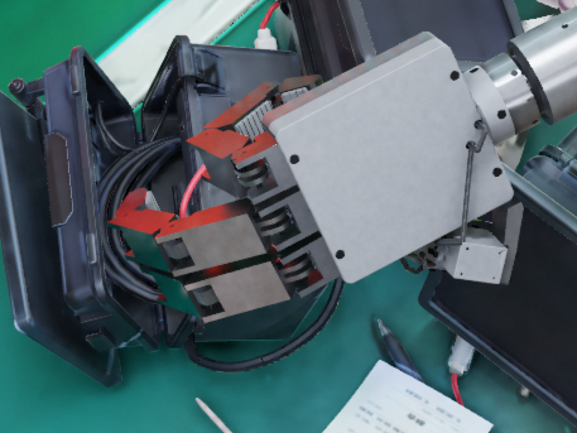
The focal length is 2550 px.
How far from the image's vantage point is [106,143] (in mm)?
1587

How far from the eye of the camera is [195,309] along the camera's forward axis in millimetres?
1372

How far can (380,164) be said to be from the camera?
4.340 feet

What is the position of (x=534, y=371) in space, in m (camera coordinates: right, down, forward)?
(0.145, 0.091, 1.502)

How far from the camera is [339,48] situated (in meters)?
1.525

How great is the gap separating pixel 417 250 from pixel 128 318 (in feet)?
0.632

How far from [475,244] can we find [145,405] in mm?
304

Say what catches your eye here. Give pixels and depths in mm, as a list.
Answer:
- white paper note (418, 418): 1539 mm
- red wire (458, 355): 1556 mm

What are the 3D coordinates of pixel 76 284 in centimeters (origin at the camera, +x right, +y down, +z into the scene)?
(-12.3, 4.0, 148.0)

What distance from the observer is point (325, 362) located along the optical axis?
156.8cm

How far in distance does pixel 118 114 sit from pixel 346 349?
8.26 inches

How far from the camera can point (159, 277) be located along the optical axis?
1389mm

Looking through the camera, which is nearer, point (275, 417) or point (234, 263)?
point (234, 263)

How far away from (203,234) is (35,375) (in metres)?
0.277

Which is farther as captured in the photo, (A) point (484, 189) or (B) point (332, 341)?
(B) point (332, 341)

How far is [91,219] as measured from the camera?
1.487 meters

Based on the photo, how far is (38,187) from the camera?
154.6 cm
